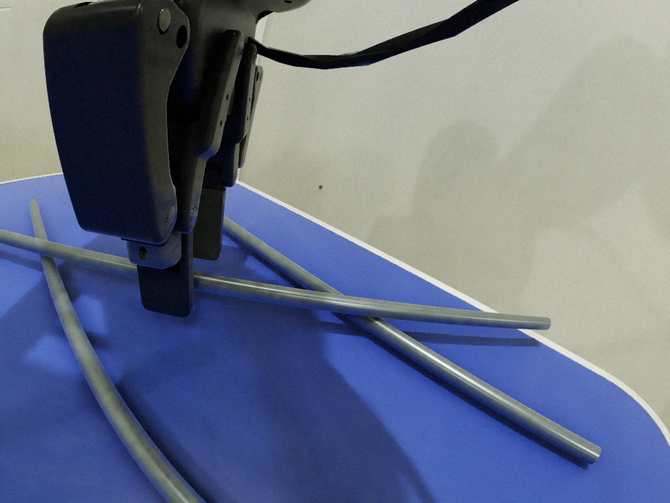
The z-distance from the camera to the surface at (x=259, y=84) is 6.0 in.
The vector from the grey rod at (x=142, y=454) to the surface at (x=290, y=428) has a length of 1.9 in.
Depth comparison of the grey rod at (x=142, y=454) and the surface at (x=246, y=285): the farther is the surface at (x=246, y=285).
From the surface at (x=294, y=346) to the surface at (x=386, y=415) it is 1.9 in.
